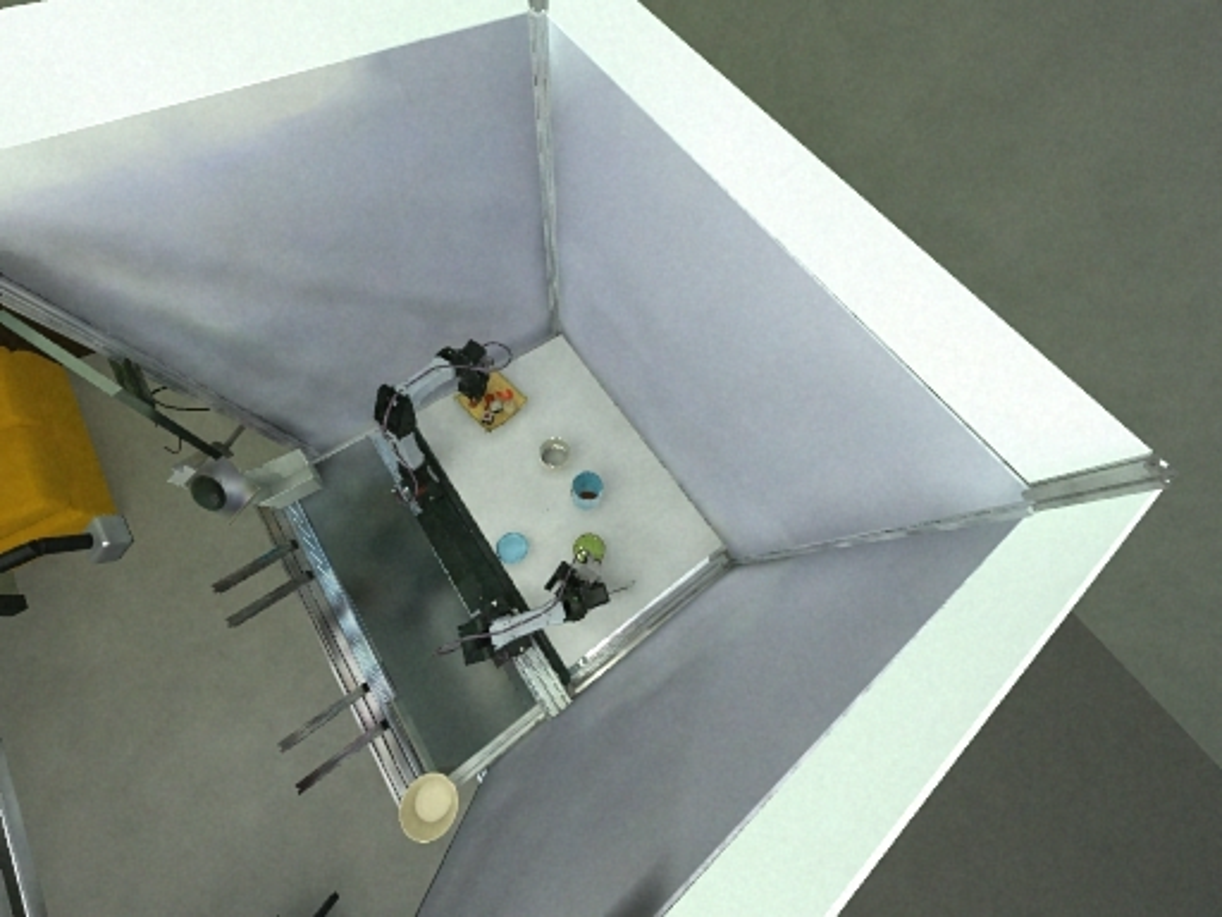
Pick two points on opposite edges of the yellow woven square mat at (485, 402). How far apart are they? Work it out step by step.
Real size: about 21.0 cm
Opposite edges: (471, 417), (508, 381)
Apparent size = sqrt((508 - 471)^2 + (417 - 381)^2) = 52 px
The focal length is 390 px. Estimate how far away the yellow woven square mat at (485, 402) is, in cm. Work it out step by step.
Distance from the camera = focal length * real size / apparent size = 390 * 21.0 / 52 = 157.5 cm
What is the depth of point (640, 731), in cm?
71.3
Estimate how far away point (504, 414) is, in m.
1.54
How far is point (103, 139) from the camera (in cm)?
60.7
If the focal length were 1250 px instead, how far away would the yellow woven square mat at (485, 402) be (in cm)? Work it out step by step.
Distance from the camera = focal length * real size / apparent size = 1250 * 21.0 / 52 = 504.8 cm
